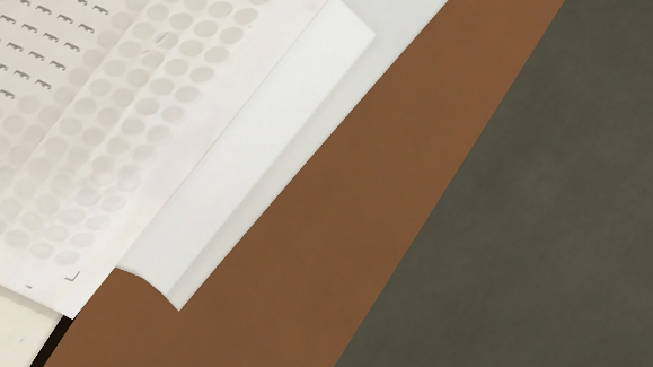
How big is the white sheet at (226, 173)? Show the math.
True size ≈ 25.0 cm
Endpoints: (143, 277), (356, 13)
Apparent size = √((356 − 143)² + (277 − 13)²) = 339 px
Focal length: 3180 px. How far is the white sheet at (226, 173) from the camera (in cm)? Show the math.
Distance = focal length × true size / apparent size = 3180 × 25.0 / 339 = 234.5 cm
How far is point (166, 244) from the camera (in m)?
2.267
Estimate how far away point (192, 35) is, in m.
2.374
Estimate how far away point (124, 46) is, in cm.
240.4
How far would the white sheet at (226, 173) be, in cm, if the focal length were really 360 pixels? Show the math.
Distance = focal length × true size / apparent size = 360 × 25.0 / 339 = 26.5 cm
